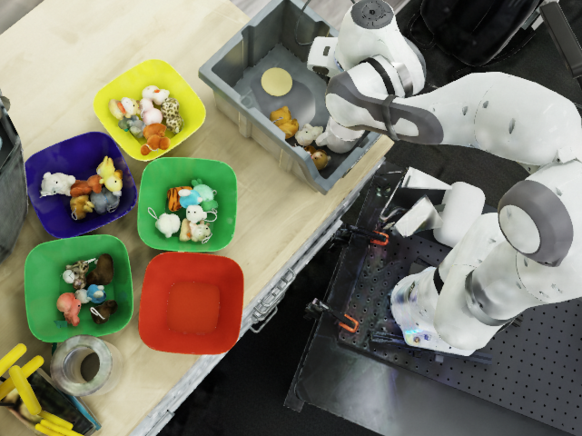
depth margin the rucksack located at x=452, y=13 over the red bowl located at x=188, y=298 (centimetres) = 109
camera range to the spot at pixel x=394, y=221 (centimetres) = 154
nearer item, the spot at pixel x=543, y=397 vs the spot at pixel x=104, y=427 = spot at pixel x=104, y=427
